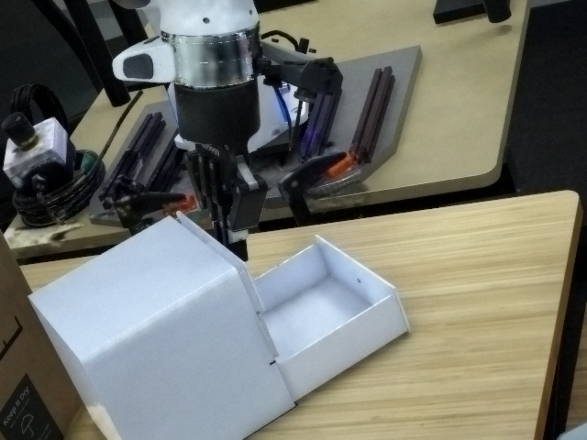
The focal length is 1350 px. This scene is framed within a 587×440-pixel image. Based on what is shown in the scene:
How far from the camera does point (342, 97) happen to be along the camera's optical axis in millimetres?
1817

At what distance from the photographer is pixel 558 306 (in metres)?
1.266

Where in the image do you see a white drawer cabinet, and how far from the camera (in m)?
(121, 341), 1.163 m

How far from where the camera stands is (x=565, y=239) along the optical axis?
1.355 metres

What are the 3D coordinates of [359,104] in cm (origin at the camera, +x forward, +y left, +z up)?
(178.3, -8.8, 15.3)

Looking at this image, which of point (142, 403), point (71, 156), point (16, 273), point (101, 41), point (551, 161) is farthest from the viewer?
point (551, 161)

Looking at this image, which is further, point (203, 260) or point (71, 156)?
point (71, 156)

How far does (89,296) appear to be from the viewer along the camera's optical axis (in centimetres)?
124.1

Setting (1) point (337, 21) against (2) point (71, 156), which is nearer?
(2) point (71, 156)

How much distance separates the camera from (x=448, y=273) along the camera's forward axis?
4.509ft

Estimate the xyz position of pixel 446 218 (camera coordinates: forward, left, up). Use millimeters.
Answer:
(1466, -166, 1)

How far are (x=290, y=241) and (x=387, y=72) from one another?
0.353m

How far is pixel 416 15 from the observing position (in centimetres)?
200.7

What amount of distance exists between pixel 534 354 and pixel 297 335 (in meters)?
0.256

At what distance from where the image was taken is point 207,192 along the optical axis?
125.7 centimetres

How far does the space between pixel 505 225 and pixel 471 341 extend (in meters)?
0.191

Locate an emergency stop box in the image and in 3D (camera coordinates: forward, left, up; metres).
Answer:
[36,151], at (1.815, 0.346, 0.092)

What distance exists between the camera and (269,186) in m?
1.679

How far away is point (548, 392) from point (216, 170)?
357 mm
